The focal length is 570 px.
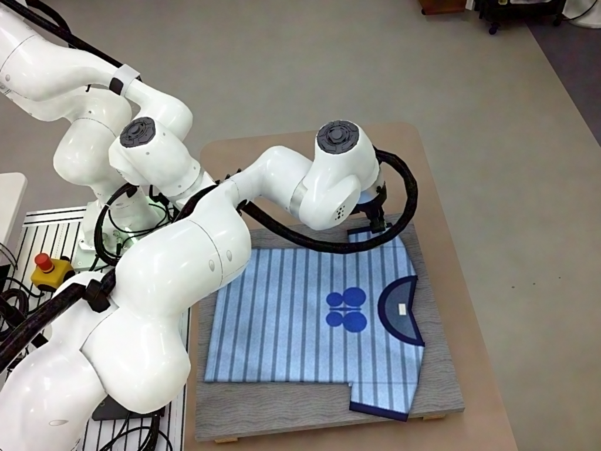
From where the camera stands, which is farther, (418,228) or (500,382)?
(500,382)

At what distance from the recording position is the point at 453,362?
1.125 metres

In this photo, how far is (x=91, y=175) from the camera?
124.6 centimetres

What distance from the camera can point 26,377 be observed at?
26.48 inches

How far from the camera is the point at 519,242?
2406mm

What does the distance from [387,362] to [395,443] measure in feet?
0.484

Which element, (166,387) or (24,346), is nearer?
(24,346)

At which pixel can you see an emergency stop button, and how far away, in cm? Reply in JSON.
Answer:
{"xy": [53, 278], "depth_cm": 143.7}

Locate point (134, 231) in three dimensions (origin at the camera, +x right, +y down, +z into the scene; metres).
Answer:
(-0.433, 0.015, 1.488)

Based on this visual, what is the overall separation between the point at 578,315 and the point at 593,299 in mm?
99

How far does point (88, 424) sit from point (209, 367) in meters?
0.395

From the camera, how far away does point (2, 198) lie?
1.617 metres

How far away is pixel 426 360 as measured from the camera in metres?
1.035

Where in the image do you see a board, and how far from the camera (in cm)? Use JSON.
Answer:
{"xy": [294, 401], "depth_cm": 100.3}

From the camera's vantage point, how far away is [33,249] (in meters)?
1.577

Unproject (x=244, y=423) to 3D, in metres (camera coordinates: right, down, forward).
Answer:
(-0.096, 0.341, 0.984)

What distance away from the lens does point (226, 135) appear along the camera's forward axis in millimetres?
2967

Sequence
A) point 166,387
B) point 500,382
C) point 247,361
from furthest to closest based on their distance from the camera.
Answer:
point 500,382 → point 247,361 → point 166,387

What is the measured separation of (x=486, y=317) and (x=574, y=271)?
17.23 inches
